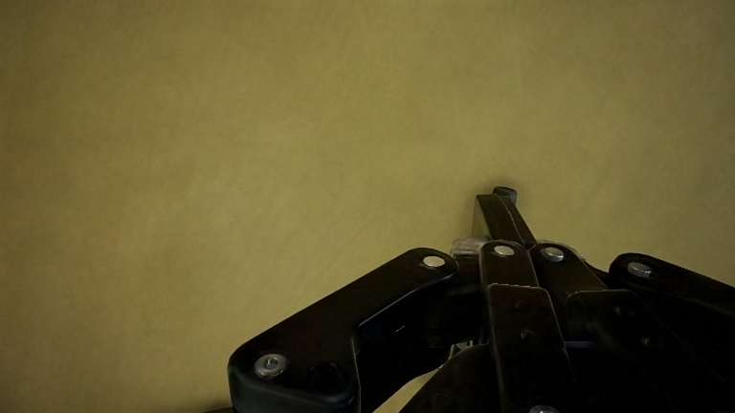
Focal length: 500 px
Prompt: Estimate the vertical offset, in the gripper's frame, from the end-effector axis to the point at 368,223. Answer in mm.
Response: The gripper should go 50 millimeters down.

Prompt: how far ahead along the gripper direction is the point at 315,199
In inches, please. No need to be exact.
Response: About 4 inches.

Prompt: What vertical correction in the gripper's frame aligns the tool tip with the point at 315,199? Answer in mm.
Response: Move 36 millimeters down.

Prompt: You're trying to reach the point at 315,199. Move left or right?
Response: Pretty sure it's left.

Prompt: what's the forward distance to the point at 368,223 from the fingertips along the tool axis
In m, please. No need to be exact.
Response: Around 0.10 meters forward.

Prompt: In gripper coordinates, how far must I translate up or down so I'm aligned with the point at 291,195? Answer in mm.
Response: Shift 34 millimeters down.

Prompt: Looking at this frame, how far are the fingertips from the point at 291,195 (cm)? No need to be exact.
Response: About 14 centimeters.

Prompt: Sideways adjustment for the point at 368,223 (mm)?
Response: Looks like 44 millimeters to the left.

